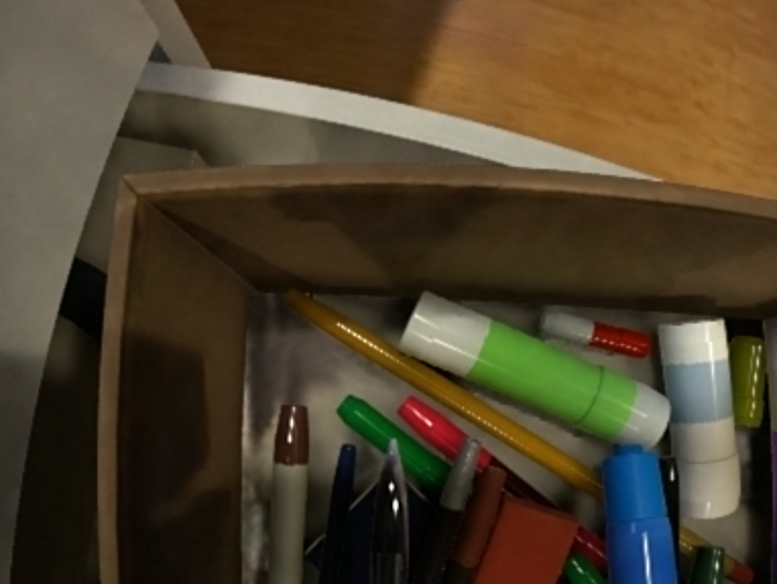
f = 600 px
Q: what depth is the brown writing implement at pixel 472,538 at
Use cm. A rough figure will do.
A: around 15 centimeters
Q: For a 4 centimeters opening, is the green glue stick at pixel 454,326 narrow enough?
A: yep
Q: depth of the thin dark blue pen at pixel 338,509
Use cm. A rough figure will do.
A: around 16 centimeters
Q: Depth reading at the red eraser at pixel 523,572 (cm)? A rough figure will do.
A: around 15 centimeters
